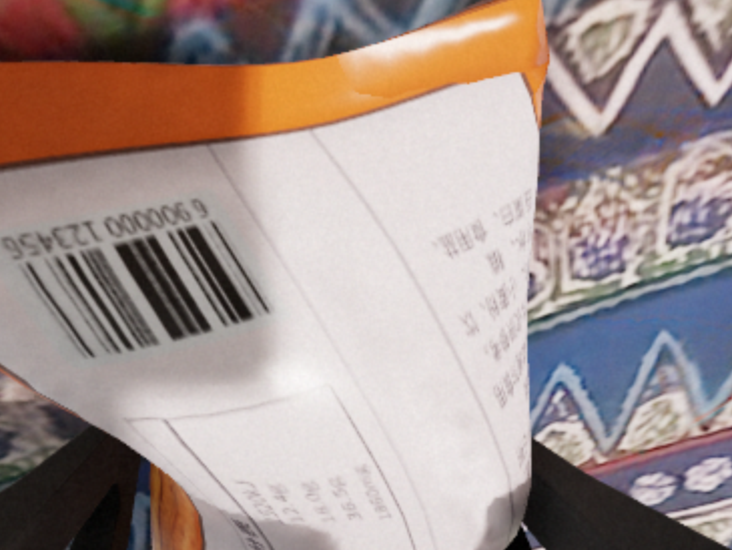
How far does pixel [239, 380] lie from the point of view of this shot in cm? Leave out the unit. 6.3
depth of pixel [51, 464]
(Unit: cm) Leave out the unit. 8.0
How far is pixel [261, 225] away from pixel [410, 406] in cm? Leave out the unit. 2.7
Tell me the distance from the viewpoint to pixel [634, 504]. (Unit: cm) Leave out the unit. 7.6
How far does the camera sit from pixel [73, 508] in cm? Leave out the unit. 7.8
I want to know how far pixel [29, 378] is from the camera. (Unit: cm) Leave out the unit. 6.1
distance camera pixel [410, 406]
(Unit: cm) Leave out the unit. 7.0
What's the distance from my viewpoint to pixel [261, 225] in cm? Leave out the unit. 6.9
